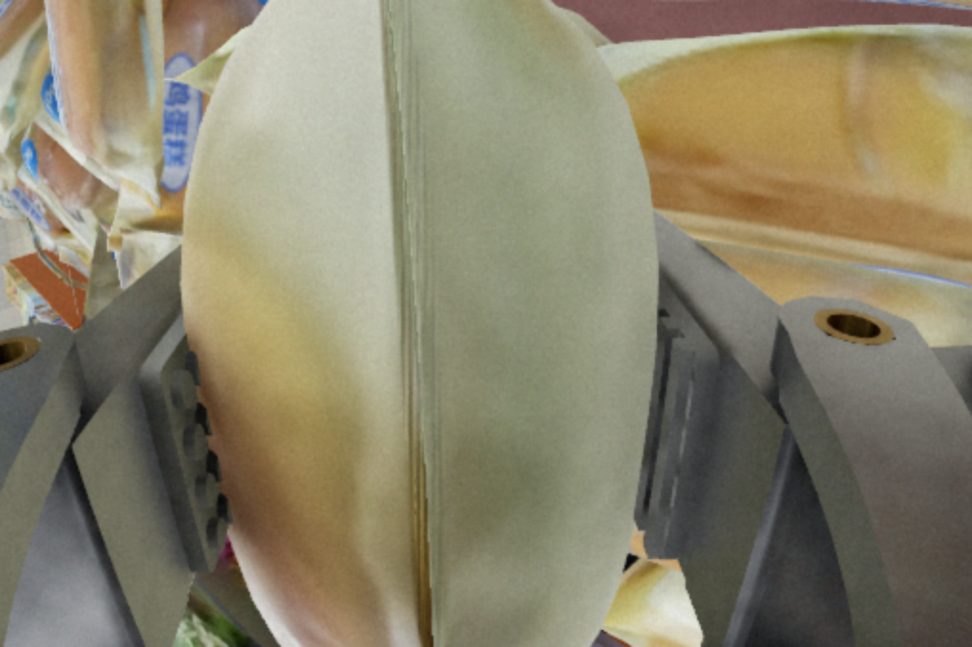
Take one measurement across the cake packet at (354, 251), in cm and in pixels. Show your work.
Physical size ≈ 3.8 cm
Edge pixels: (181, 251), (656, 251)
Size in the image = 656 - 181 = 475 px
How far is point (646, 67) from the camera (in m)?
0.150
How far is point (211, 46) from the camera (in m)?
0.273
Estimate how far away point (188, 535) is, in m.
0.062
